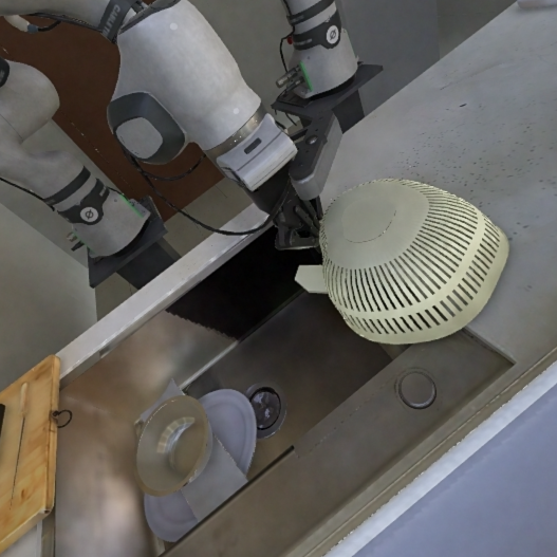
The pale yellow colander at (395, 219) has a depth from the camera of 14.6 in.
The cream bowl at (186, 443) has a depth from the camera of 24.3 in.
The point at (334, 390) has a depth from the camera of 24.3 in.
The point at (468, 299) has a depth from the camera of 14.3 in.
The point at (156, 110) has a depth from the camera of 12.5 in.
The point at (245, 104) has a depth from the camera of 12.7 in.
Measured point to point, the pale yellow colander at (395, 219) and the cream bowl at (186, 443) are 21.5 in apart.
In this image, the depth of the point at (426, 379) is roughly 14.3 in.
